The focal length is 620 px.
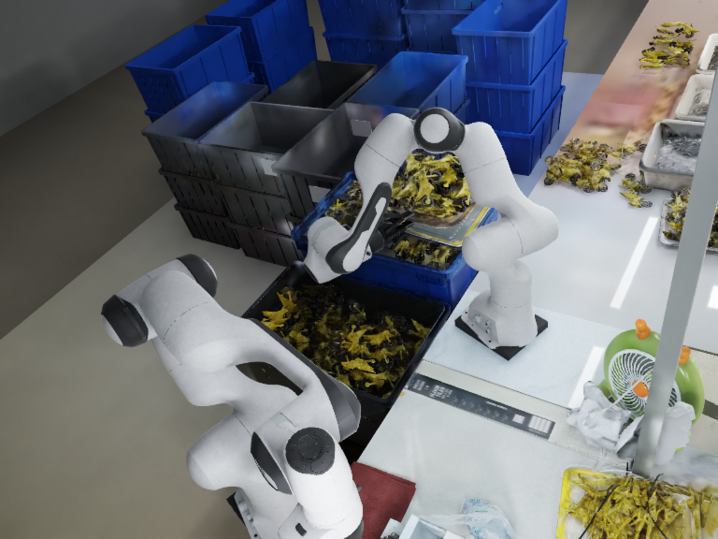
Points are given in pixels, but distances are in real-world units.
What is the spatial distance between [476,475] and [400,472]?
18.3 cm

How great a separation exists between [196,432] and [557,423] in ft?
5.410

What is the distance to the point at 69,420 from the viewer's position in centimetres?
283.3

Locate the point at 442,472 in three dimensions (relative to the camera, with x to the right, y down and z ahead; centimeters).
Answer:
(20.3, 49.0, 151.0)

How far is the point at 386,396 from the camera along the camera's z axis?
5.996 ft

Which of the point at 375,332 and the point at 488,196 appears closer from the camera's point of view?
the point at 488,196

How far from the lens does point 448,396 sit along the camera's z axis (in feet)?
5.494

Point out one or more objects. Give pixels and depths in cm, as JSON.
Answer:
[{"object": "crumpled white sheet", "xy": [606, 438], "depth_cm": 142.8}]

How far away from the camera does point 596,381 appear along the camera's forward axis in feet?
5.355

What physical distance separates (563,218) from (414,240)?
1.792ft

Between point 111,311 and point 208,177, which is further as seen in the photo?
point 208,177

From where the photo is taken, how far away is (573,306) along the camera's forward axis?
184.6cm

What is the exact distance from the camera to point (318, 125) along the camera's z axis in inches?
113.61

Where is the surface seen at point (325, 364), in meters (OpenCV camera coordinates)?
(-0.103, 0.294, 1.936)

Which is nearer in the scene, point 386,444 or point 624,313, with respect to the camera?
point 386,444

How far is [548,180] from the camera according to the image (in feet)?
7.633

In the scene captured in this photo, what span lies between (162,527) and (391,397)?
4.056 ft

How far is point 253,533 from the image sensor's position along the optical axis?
4.748ft
